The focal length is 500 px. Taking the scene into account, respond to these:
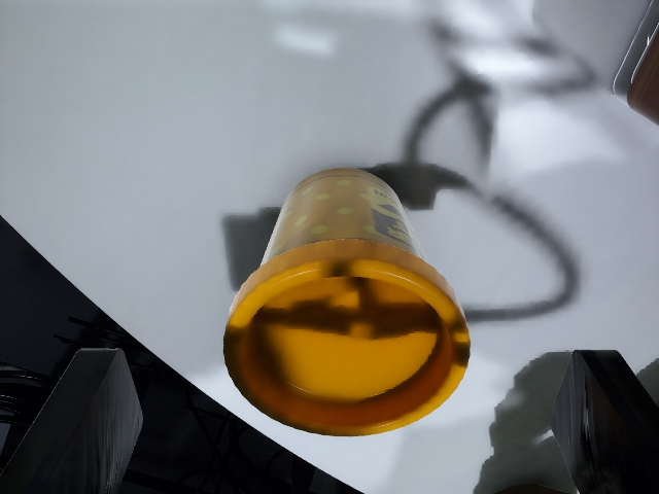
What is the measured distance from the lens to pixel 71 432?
73 millimetres

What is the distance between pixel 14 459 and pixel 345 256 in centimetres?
5.8

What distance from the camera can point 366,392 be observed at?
4.67 inches

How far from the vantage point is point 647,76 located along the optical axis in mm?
113

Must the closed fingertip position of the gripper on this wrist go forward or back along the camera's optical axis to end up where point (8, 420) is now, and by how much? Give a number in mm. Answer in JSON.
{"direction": "forward", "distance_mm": 315}

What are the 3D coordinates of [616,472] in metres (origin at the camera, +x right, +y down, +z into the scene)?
(0.044, 0.035, 0.076)

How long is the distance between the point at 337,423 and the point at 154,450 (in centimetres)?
144.2

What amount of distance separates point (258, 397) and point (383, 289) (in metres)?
0.037

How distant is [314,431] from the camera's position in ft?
0.377

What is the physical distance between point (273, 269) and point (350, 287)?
0.017 m

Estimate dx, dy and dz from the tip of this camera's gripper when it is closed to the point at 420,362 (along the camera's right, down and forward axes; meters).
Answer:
(0.017, 0.006, 0.007)

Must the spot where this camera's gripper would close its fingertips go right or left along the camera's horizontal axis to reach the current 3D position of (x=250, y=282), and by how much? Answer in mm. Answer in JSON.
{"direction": "left", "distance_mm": 19}

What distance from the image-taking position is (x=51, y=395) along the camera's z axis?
0.079 meters

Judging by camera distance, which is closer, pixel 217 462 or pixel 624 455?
pixel 624 455

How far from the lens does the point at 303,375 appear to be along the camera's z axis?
4.55 inches

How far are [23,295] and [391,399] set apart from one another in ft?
2.510

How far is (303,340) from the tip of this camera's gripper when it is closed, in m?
0.010

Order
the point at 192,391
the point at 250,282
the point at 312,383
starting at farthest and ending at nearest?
1. the point at 192,391
2. the point at 312,383
3. the point at 250,282

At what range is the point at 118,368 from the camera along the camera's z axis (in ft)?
0.289

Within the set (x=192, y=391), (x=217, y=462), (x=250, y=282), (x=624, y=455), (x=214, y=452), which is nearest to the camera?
(x=624, y=455)

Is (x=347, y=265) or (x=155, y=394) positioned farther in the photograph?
(x=155, y=394)

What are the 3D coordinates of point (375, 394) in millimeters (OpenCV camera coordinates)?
(11, 35, 119)

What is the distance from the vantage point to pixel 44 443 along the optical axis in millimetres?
72

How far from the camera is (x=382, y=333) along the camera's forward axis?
0.108 m

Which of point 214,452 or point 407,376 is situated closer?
point 407,376

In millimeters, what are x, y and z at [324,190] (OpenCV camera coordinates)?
(-1, -14, 126)

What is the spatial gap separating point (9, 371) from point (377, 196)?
0.451 m
